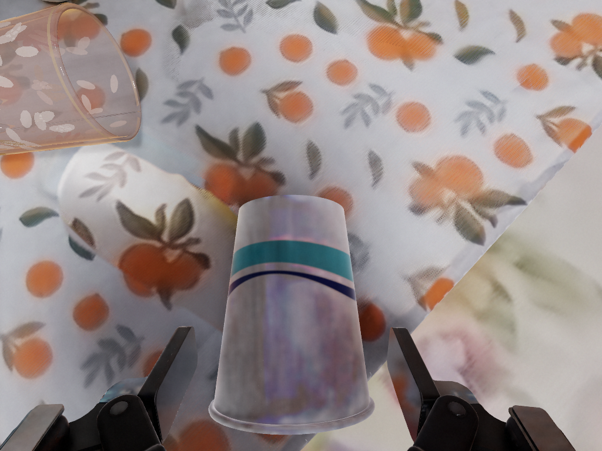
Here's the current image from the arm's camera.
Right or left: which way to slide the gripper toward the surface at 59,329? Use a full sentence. To line up with the surface at 59,329, the gripper must shift left.
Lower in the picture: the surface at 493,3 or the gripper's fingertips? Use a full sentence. In the picture, the gripper's fingertips appear lower than the surface at 493,3.
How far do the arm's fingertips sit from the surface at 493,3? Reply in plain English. Straight-line range from the fingertips to the surface at 493,3: 244 millimeters.
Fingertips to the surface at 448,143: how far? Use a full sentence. The separation between the fingertips and the surface at 448,143 measures 142 millimeters.
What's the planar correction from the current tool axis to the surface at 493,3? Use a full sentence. Aligning the claw with the surface at 493,3 in the tool frame takes 132 millimeters right and 166 millimeters up.
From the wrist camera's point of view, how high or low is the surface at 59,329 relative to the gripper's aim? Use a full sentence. In the eye-in-hand camera, the up/down gap between the gripper's aim and the surface at 59,329 is 17 millimeters down.
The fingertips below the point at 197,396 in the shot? Nope.
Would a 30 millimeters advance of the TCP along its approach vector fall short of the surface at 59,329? nope
